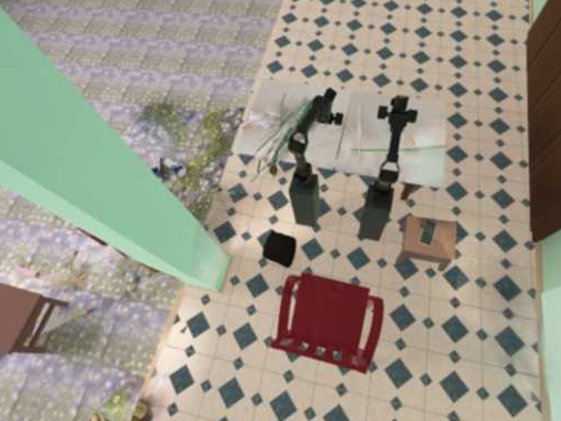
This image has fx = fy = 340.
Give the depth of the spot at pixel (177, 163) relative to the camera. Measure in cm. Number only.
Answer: 279
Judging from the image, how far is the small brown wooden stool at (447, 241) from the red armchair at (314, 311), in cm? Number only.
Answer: 87
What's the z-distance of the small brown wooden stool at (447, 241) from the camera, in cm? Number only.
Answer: 196
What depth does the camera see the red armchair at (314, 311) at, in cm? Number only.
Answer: 188
